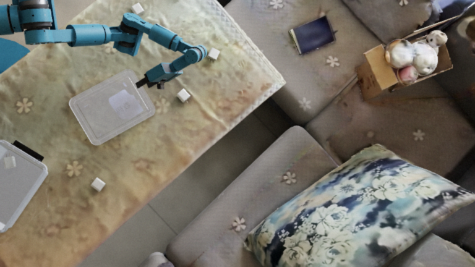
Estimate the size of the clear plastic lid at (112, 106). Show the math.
Actual size ≈ 30.4 cm
Opposite edges: (80, 124), (144, 89)
Size in pixels = √((144 − 80)² + (124 − 89)²) = 73 px
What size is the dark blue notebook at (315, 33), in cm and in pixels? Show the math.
Actual size ≈ 21.3 cm
Opposite edges: (294, 42), (330, 28)
Size in pixels = √((330 − 294)² + (42 − 28)²) = 39 px
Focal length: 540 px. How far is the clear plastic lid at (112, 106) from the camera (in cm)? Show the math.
Distance = focal length × actual size / size in pixels = 540 × 30.4 / 73 = 224.9 cm
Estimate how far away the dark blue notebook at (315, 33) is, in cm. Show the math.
Distance = focal length × actual size / size in pixels = 540 × 21.3 / 39 = 294.9 cm
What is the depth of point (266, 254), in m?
2.486
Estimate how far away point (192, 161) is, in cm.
229.2
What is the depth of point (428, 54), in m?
2.456
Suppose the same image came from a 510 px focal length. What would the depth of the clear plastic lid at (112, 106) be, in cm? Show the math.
Distance = focal length × actual size / size in pixels = 510 × 30.4 / 73 = 212.4 cm
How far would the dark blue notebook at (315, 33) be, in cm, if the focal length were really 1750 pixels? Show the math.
Distance = focal length × actual size / size in pixels = 1750 × 21.3 / 39 = 955.8 cm
